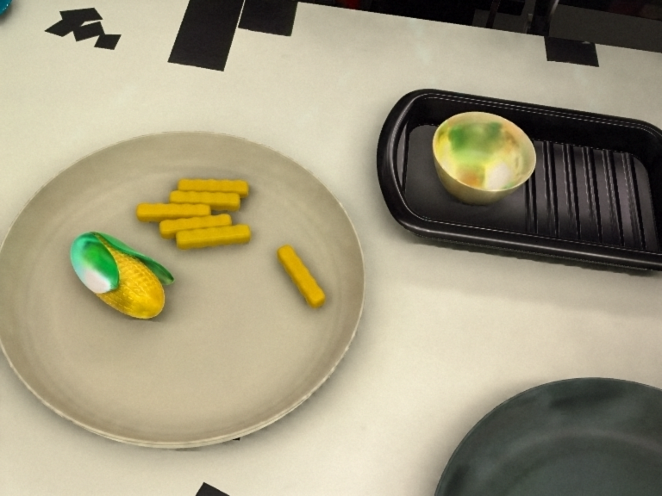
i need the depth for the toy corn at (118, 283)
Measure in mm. about 520 mm
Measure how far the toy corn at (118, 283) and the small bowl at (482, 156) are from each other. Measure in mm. about 316 mm
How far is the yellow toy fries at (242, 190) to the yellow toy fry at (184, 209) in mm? about 47 mm
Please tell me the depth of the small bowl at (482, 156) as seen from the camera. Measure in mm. about 659 mm
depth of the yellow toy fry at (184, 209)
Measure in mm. about 591 mm
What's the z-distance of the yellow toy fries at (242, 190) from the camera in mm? about 603 mm
